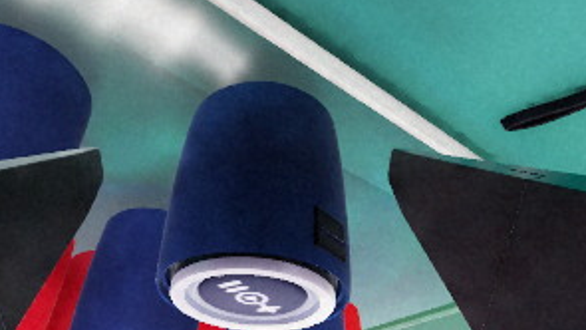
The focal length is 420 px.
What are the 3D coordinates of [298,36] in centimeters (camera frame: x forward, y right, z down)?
(19.9, 0.2, -6.1)

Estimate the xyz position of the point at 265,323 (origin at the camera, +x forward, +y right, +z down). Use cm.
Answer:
(21.0, -1.5, 7.5)

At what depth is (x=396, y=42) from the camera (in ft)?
0.762

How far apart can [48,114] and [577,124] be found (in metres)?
0.307

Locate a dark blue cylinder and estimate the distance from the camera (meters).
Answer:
(273, 227), 0.162 meters

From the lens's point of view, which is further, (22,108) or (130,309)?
(130,309)

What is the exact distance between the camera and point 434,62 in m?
0.244

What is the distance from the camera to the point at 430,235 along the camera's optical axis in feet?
0.353

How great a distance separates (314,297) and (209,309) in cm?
5.1

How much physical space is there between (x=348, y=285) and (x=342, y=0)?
0.135 metres

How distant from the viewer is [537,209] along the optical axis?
0.074 meters

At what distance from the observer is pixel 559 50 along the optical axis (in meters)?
0.243

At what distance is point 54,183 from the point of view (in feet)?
0.310

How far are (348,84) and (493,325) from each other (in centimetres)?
13.9

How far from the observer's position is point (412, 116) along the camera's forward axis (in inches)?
9.42

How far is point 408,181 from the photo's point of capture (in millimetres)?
116
